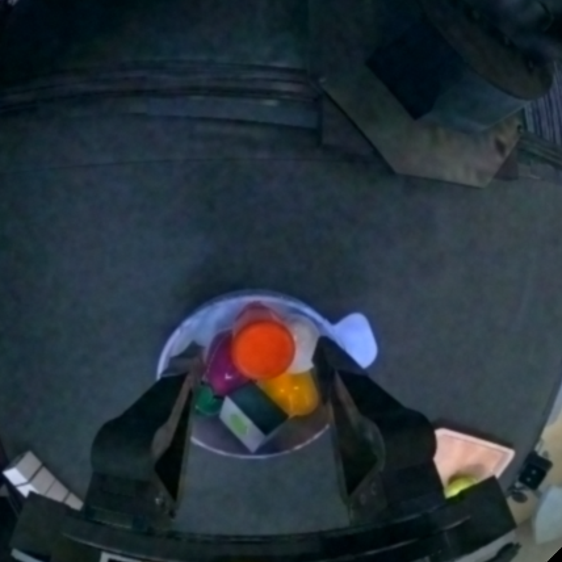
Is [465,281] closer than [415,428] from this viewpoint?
No

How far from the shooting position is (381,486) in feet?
0.253

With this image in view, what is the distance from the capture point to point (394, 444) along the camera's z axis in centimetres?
8.1

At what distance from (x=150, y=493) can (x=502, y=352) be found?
336 millimetres

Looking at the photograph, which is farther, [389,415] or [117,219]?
[117,219]

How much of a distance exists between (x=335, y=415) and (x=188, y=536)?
79 mm

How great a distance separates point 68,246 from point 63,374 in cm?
11.9

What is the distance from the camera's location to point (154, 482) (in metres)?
0.076

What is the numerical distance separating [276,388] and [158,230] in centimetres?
13.8

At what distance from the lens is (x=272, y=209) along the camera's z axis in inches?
8.37

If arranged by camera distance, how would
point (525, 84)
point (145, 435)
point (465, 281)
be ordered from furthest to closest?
point (465, 281) > point (525, 84) > point (145, 435)

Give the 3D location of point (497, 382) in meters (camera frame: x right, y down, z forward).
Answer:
(0.242, 0.121, 0.274)

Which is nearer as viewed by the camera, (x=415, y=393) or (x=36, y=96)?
(x=36, y=96)

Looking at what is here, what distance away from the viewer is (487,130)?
0.186 metres

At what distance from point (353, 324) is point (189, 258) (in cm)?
12.1

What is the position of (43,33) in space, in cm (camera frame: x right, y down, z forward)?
(-22.2, -22.9, 15.5)

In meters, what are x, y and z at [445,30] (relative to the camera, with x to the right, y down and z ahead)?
(0.086, -0.115, 0.098)

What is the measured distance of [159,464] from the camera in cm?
10.5

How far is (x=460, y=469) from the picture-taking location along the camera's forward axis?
0.959 ft

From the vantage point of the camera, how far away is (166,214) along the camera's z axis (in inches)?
8.04

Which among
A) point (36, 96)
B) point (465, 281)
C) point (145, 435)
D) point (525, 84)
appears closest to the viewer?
point (145, 435)

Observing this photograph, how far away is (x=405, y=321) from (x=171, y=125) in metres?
0.240

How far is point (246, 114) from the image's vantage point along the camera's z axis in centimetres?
19.7
